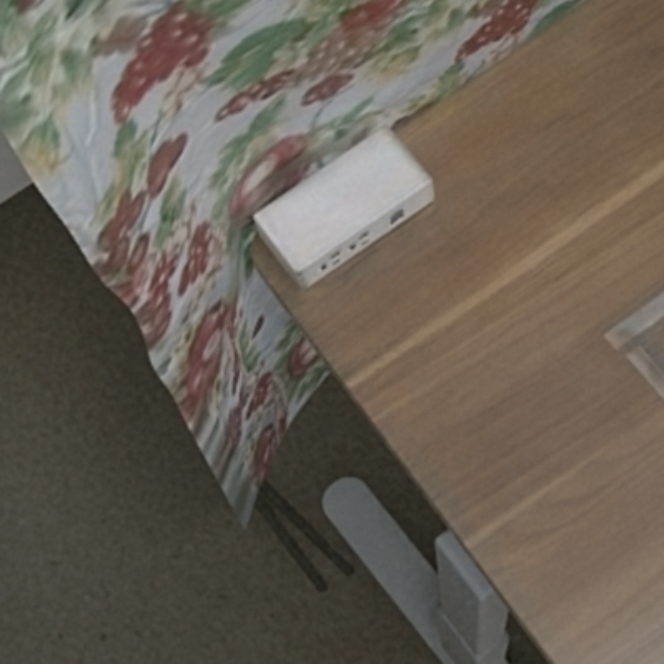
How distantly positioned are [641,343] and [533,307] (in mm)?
96

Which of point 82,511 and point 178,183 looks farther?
point 82,511

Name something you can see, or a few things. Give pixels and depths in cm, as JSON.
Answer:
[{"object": "white power outlet box", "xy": [345, 192], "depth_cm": 123.7}]

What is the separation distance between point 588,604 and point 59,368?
122.5 cm

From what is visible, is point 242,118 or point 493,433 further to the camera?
point 493,433

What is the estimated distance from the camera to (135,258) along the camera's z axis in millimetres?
1025

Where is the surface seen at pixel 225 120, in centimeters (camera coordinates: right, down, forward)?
(-8.1, -16.0, 107.8)

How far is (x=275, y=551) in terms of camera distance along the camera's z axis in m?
2.070

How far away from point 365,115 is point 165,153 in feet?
0.956

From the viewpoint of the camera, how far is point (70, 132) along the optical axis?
872mm

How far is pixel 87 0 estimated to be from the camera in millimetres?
815

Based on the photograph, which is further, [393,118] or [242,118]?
[393,118]

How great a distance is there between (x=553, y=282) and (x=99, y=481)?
1.070 metres

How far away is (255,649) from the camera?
2.026m

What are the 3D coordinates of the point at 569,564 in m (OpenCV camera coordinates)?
(0.193, 0.189, 1.164)

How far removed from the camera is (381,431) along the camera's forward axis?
3.983ft

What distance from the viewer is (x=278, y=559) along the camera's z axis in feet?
6.775

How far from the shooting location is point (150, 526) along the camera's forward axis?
2.098m
